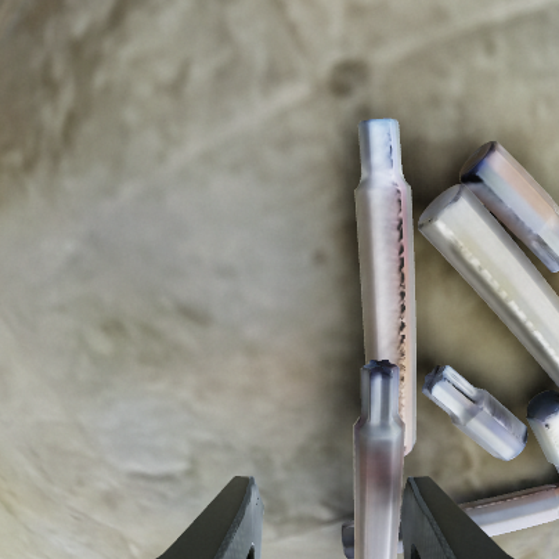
How far is the point at 529,198 away from the point at 404,249 in mm? Number only.
27
how far away is the point at 280,410 from the camera in this shot
[mm] Number only.
107
What distance is the point at 249,186 from the camera at in mm? Number only.
93
